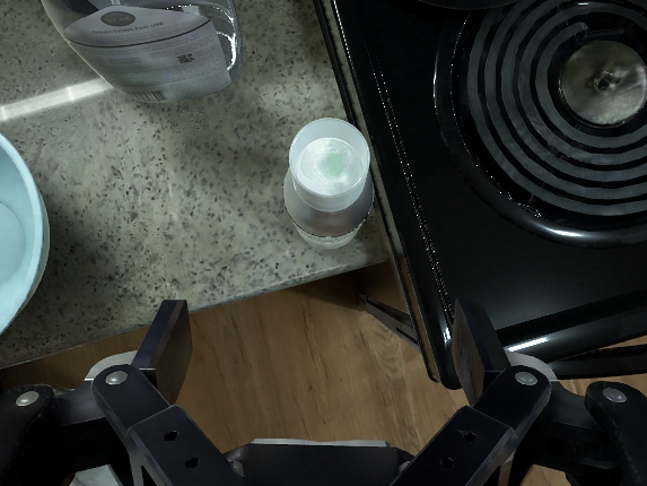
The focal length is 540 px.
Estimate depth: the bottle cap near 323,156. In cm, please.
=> 22.6cm
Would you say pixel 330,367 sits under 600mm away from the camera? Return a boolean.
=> false
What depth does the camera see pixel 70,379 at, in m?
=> 1.284m
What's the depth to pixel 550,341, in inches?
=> 14.4in
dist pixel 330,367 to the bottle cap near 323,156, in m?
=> 1.107m
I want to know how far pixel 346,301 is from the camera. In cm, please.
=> 129.3cm
